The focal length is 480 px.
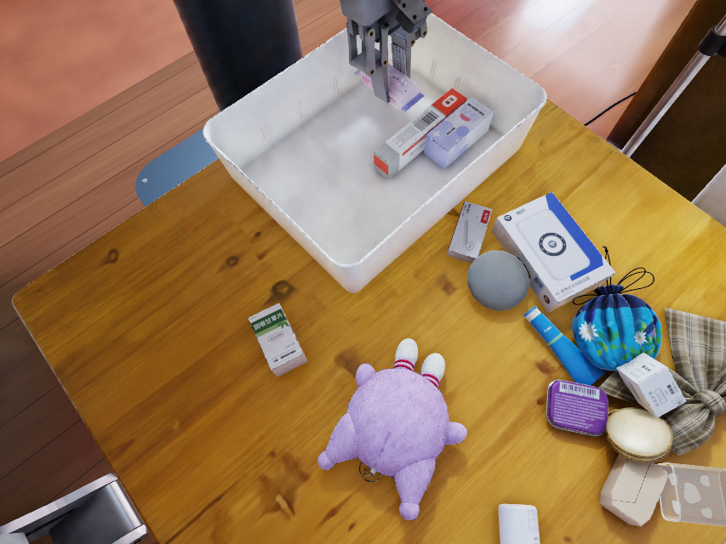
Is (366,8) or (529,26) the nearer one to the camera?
(366,8)

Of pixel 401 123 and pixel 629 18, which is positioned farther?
pixel 629 18

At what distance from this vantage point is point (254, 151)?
601 mm

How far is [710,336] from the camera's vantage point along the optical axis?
496 mm

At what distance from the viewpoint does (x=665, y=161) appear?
3.786ft

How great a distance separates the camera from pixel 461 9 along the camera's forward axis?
5.339 feet

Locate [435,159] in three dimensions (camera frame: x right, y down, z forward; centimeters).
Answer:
(9.0, -13.9, 59.3)

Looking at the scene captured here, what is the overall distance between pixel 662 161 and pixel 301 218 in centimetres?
101.6

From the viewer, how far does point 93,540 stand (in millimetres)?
212

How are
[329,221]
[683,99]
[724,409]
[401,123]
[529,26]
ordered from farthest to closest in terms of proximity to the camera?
[529,26] > [683,99] > [401,123] > [329,221] > [724,409]

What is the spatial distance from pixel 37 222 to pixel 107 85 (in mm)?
504

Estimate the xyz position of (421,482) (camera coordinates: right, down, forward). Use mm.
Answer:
(51, 182, 416)

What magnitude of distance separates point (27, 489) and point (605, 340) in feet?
3.931

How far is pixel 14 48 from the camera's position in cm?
161.1

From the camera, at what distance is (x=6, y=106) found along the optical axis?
1507 millimetres

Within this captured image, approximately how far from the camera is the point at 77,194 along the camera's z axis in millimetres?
1365

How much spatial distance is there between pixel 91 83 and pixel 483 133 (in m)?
1.436
